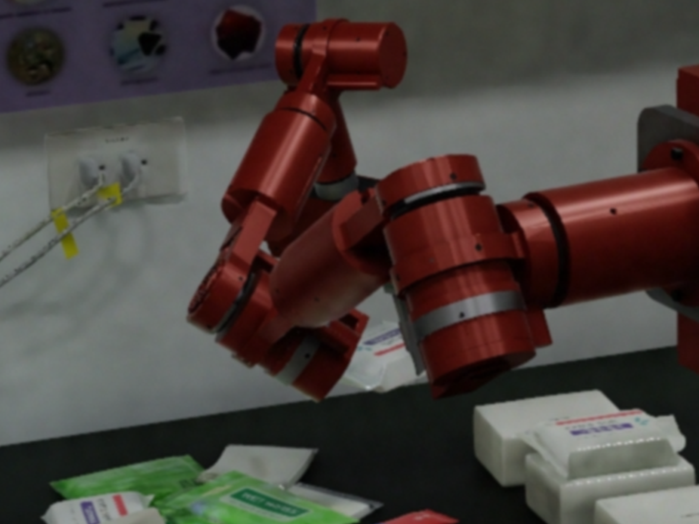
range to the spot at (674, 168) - 8.0 feet
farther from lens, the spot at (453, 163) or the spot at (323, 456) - the spot at (323, 456)
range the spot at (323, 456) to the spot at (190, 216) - 0.8 feet
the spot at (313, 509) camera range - 9.5 feet
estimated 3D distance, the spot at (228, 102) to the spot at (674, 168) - 2.5 feet
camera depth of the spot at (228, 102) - 10.2 feet
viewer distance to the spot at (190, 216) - 10.3 feet
